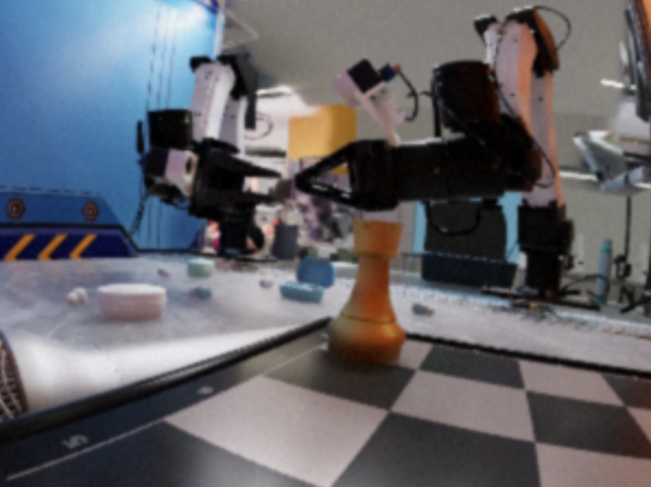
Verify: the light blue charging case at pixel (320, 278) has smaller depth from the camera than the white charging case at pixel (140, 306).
No.
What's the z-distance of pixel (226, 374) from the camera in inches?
I'd say 3.8 inches.
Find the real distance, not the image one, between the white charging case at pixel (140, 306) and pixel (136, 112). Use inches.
Around 32.5 inches, point to point.
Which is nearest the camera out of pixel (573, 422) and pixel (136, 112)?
I'd say pixel (573, 422).
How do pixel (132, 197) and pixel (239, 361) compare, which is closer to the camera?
pixel (239, 361)
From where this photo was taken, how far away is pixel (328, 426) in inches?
I'd estimate 2.9 inches.
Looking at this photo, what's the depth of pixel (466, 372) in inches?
I'd estimate 4.7 inches.
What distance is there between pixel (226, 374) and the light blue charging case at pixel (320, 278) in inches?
roughly 16.3 inches
